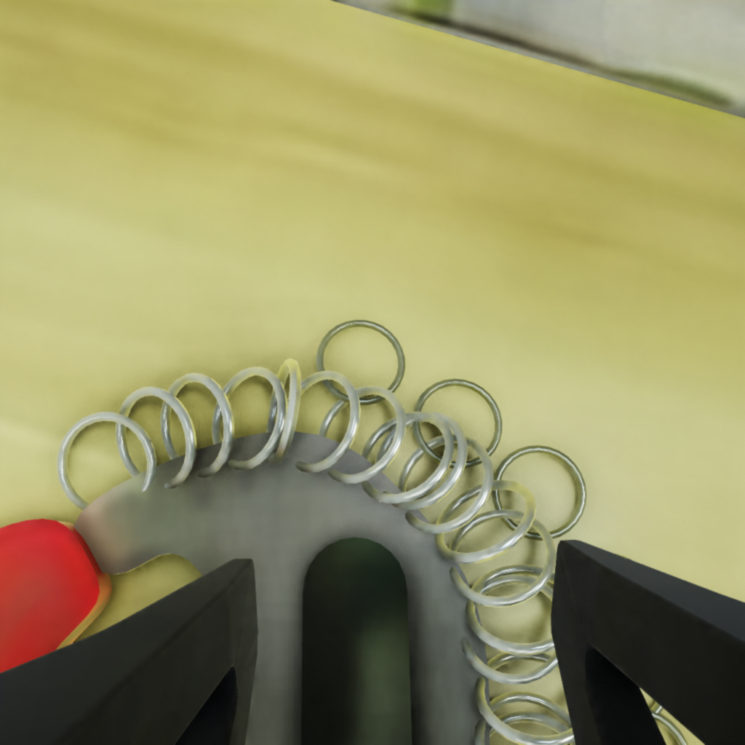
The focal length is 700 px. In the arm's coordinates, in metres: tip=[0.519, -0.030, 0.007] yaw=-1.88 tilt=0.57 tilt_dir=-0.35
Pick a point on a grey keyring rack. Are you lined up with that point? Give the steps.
Grey keyring rack: pixel (186, 497)
Spot straight below the gripper: (385, 581)
Offset right in the image ≈ -0.046 m
Offset up in the image ≈ 0.019 m
Image right, in the arm's axes = (cos(yaw), sin(yaw)) = (cos(-1.88), sin(-1.88)) = (-0.304, -0.953)
Image up, in the arm's axes = (-sin(yaw), cos(yaw)) = (0.953, -0.304)
Move = offset right × image right + offset up × image up = -0.046 × (-0.304, -0.953) + 0.019 × (0.953, -0.304) = (0.032, 0.038) m
Goal = tip + move = (0.519, -0.030) + (0.032, 0.038) = (0.551, 0.008) m
Length of the move = √(0.032² + 0.038²) = 0.050 m
Lined up (within 0.02 m)? 0.050 ≥ 0.02, so no
